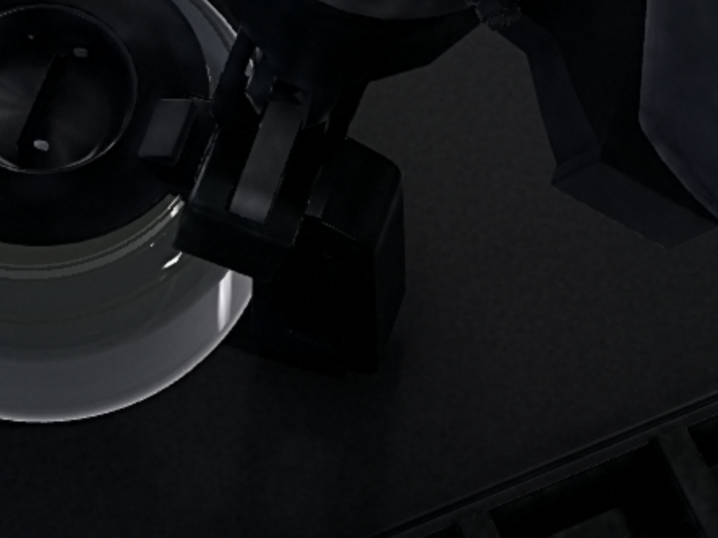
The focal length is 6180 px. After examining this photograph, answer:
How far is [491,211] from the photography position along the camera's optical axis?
1727 mm

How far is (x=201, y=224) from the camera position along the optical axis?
1505 mm

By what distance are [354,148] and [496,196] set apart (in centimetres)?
10.9

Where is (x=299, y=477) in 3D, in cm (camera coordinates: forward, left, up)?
(169.2, 1.6, -5.7)

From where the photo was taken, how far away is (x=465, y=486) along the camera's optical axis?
5.548ft

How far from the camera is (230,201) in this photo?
1505 millimetres

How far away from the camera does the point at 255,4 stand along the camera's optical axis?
4.802ft

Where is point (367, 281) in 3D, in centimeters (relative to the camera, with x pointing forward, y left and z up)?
(164.0, -0.2, -0.3)

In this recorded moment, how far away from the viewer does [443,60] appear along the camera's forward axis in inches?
68.79

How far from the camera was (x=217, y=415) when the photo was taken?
1.700m

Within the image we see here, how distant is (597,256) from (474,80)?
0.213 ft

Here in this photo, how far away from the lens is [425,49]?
1.472 m

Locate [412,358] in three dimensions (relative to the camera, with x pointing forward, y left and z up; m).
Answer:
(1.708, -0.015, -0.025)

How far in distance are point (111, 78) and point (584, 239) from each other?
0.155 meters

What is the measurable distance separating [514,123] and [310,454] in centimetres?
11.6

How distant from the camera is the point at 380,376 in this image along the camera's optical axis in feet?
5.595
